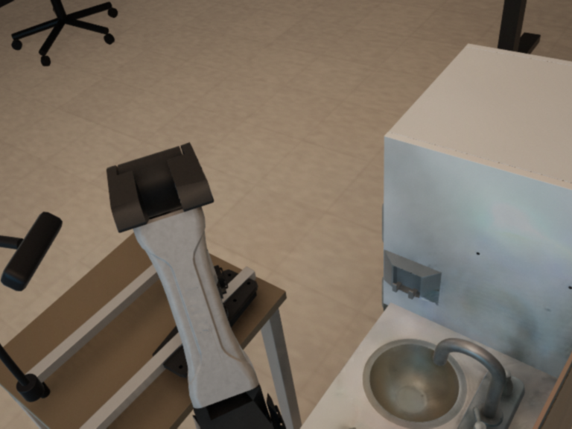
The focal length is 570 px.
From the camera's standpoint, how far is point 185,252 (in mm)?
513

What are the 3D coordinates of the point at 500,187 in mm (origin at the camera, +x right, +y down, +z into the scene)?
(278, -35, 757)

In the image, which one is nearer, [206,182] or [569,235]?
[206,182]

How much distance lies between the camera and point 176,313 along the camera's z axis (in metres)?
0.52

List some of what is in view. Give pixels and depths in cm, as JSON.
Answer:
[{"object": "faucet spout", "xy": [495, 364], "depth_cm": 78.9}]

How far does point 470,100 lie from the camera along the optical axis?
857 millimetres

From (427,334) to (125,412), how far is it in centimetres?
52.1

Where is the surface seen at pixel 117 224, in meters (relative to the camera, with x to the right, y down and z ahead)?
(-0.150, 0.009, 0.496)

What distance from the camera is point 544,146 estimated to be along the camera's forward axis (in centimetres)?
76.3

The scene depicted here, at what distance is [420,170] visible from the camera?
32.24 inches

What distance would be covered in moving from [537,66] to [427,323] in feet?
1.50

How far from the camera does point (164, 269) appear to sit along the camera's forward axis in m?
0.51

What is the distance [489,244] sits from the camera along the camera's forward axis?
0.83m

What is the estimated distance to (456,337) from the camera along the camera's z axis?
39.33 inches

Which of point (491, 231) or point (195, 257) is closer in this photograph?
point (195, 257)

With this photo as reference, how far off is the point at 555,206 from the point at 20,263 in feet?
2.04

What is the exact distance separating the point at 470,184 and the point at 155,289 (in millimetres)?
565

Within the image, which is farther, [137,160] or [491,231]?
[491,231]
